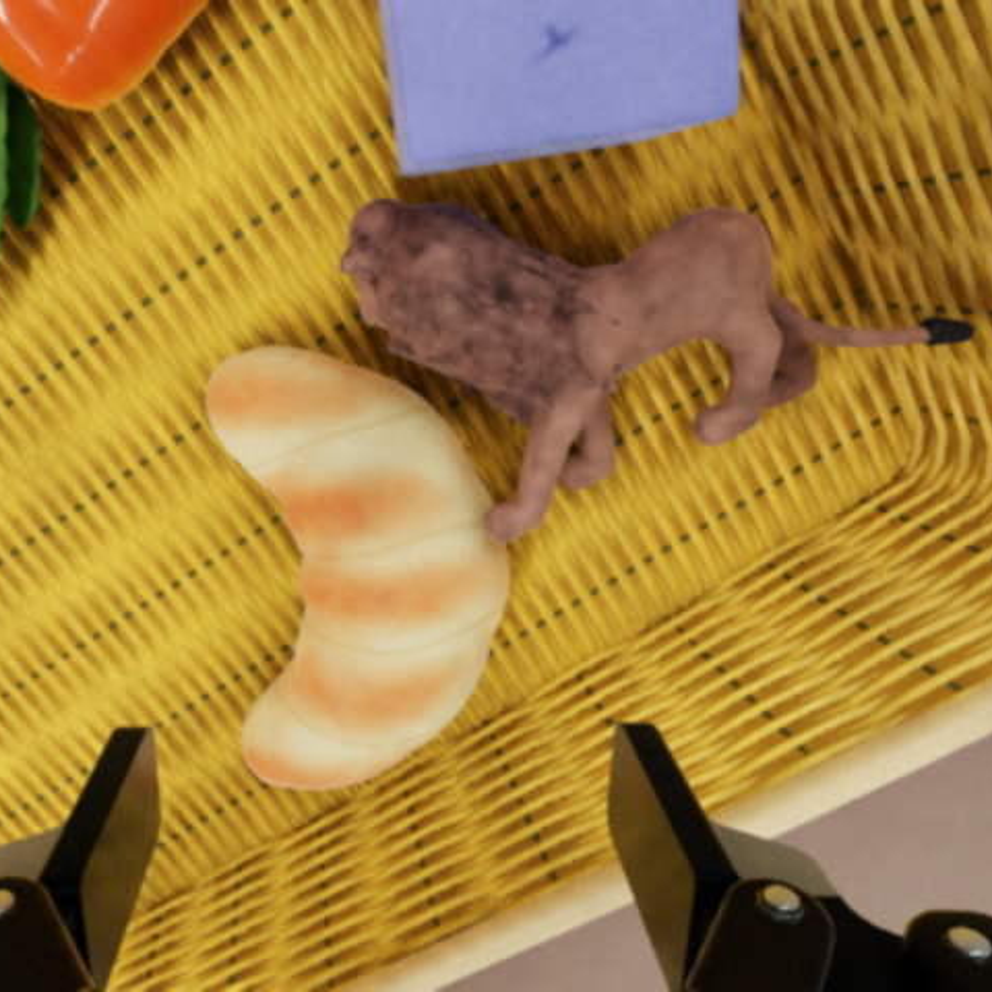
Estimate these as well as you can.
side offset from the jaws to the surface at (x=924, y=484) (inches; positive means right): +5.7
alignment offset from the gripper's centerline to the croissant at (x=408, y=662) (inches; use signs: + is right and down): +0.3, +0.5
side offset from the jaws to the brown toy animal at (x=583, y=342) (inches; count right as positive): +1.8
